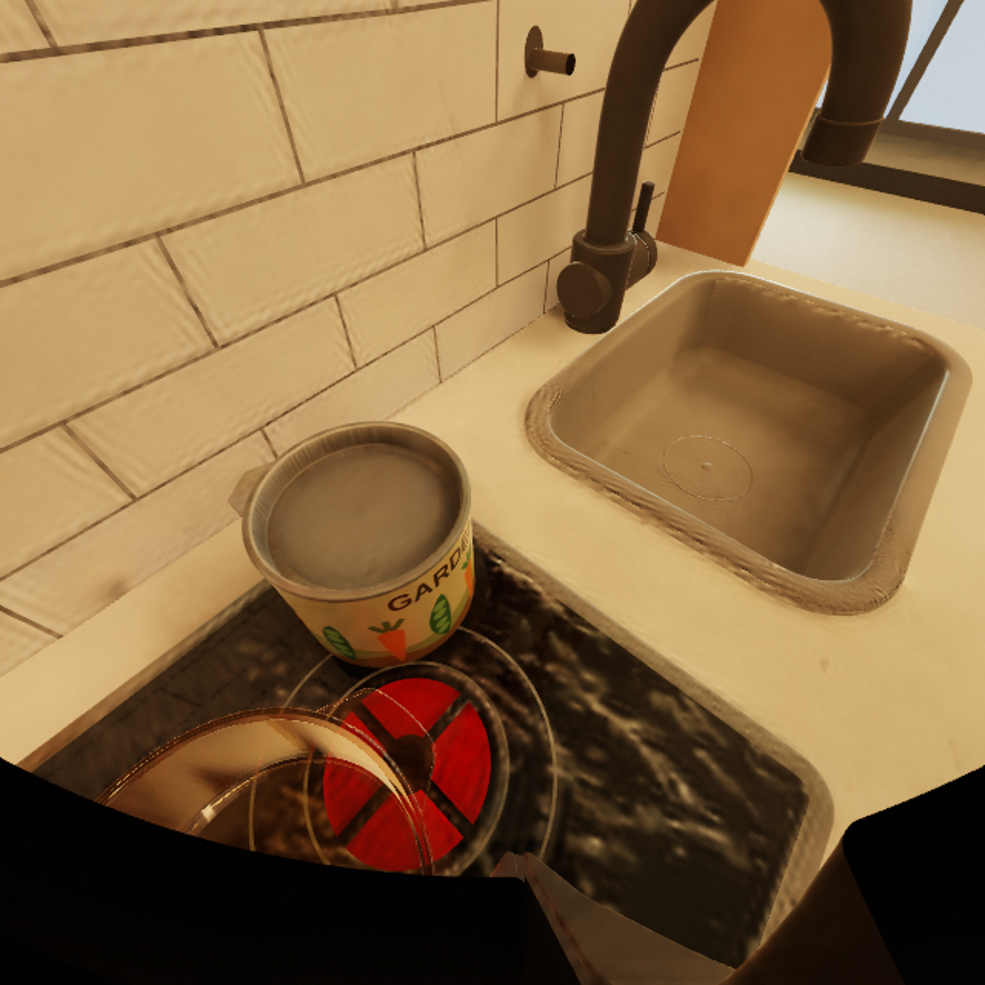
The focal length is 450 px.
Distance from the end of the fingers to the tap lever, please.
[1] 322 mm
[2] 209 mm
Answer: [1]
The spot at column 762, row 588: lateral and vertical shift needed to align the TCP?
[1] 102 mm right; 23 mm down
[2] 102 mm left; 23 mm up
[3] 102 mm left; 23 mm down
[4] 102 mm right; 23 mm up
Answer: [4]
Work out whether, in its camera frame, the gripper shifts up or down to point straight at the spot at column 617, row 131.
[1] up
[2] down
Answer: [1]
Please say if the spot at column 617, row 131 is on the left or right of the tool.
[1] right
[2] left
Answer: [1]
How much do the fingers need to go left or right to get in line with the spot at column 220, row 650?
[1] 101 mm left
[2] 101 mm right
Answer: [1]
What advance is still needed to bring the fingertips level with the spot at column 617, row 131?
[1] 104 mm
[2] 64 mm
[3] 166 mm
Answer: [3]
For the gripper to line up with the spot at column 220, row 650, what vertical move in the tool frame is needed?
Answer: 8 mm up
